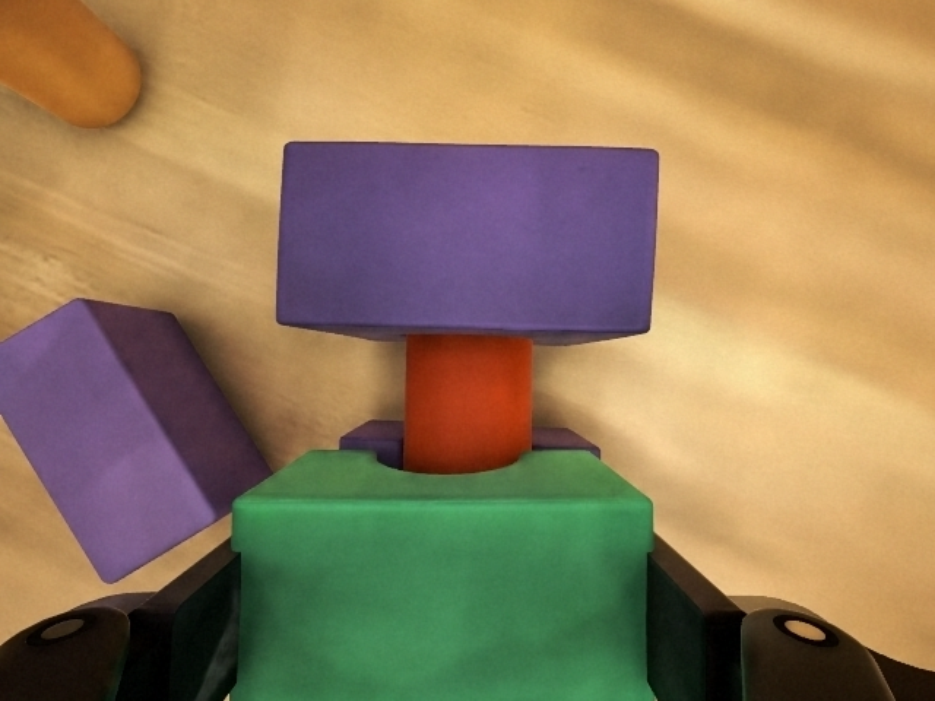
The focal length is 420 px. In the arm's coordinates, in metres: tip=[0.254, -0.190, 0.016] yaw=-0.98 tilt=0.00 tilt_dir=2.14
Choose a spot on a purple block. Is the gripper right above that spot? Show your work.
Purple block: pixel (138, 389)
Where the gripper would land: (450, 540)
Offset right in the image ≈ -0.091 m
Offset up in the image ≈ 0.037 m
Image right, in the arm's axes = (cos(yaw), sin(yaw)) = (cos(-0.98), sin(-0.98)) = (0.557, -0.830)
Image up, in the arm's axes = (-sin(yaw), cos(yaw)) = (0.830, 0.557)
Move = offset right × image right + offset up × image up = -0.091 × (0.557, -0.830) + 0.037 × (0.830, 0.557) = (-0.020, 0.096) m
Target = tip + move = (0.254, -0.190) + (-0.020, 0.096) = (0.234, -0.094) m
Length of the move = √((-0.020)² + 0.096²) = 0.098 m
Lined up (within 0.02 m)? 0.098 ≥ 0.02, so no
